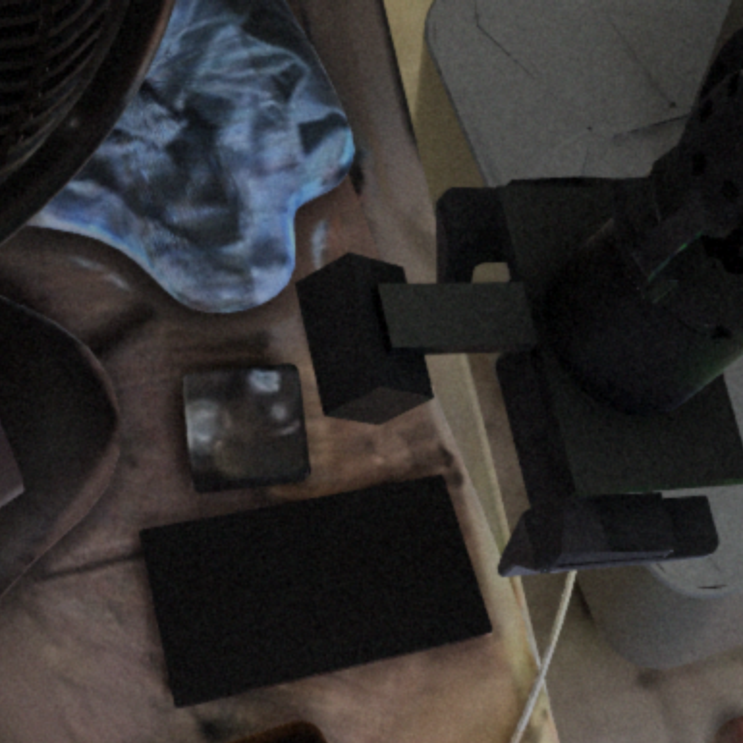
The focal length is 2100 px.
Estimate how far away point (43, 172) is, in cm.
56.8
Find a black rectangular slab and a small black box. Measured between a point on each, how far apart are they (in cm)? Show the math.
Black rectangular slab: at (307, 558), depth ≈ 82.1 cm
Small black box: at (242, 437), depth ≈ 82.8 cm
Difference in the image plane ≈ 5.5 cm
Depth difference = 82.8 − 82.1 = 0.7 cm
Total distance = √(difference in the image plane² + depth difference²) = √(5.5² + 0.7²) = 5.5 cm
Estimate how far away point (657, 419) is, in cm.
64.7
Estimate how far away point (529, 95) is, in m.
1.51
